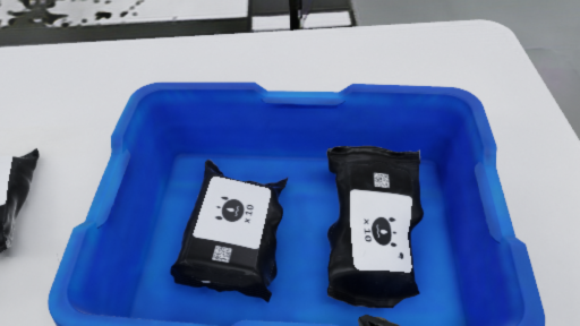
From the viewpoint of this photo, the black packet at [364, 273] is 357mm away.
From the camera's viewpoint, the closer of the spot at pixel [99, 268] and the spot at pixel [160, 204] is the spot at pixel [99, 268].
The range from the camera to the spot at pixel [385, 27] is 619mm.
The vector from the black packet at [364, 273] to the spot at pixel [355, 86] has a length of 170mm.
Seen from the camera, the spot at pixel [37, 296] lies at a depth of 389mm.
